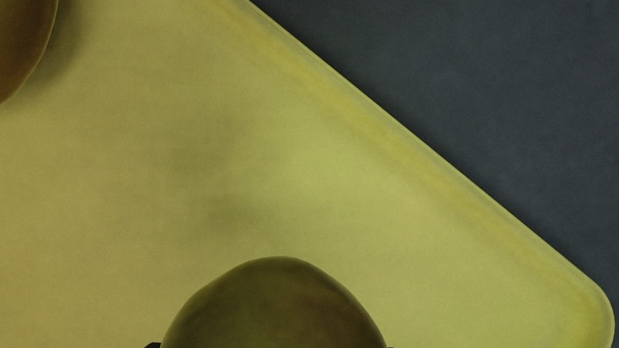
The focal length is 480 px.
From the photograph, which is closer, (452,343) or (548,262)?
(548,262)

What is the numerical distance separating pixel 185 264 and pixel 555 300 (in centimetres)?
15.3

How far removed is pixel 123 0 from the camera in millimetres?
155

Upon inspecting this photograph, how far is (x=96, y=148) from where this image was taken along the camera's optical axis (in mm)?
169

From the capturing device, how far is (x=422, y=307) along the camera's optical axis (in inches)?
7.94

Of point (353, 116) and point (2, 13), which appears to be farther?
point (353, 116)

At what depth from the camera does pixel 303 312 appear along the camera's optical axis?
0.09 meters

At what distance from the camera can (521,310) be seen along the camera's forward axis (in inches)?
8.13

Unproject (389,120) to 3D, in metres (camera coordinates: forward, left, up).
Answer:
(0.160, -0.026, 0.018)

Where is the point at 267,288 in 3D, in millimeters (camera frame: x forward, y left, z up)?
(90, 8, -22)

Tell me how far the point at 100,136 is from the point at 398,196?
11.2cm

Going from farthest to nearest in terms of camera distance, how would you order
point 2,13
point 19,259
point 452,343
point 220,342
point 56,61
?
point 452,343 → point 19,259 → point 56,61 → point 2,13 → point 220,342

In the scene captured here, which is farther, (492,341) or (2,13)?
(492,341)

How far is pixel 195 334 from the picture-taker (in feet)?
0.29

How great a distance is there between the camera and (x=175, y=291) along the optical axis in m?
0.19

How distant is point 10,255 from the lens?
0.585ft

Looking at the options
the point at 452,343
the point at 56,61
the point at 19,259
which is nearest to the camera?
the point at 56,61

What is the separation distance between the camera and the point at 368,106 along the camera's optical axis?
15.8 centimetres

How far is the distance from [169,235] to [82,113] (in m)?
0.05

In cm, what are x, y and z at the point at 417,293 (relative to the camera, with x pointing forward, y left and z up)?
(19.9, -4.4, -4.9)

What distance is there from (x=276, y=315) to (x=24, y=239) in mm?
135

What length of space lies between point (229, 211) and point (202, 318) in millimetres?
93

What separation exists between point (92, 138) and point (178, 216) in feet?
0.14
